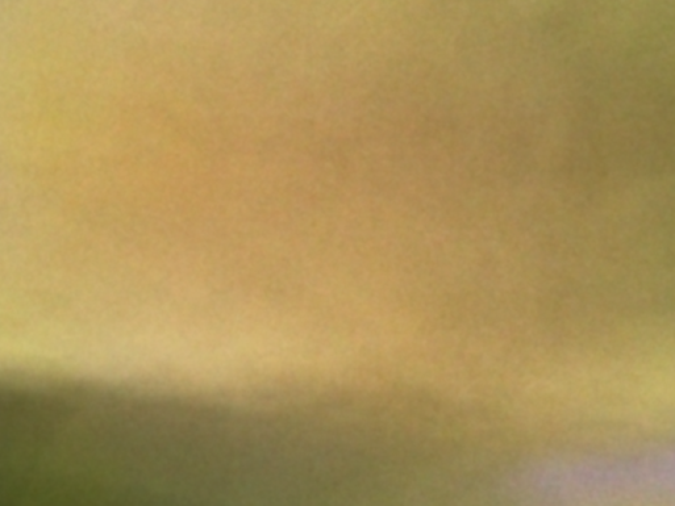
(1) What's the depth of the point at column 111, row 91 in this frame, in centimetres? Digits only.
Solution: 19.2
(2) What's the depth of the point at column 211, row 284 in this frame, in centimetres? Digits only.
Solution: 20.7
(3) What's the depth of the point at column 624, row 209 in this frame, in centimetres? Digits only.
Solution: 20.2
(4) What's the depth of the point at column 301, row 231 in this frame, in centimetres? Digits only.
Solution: 20.3
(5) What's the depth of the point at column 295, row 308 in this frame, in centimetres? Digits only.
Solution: 20.9
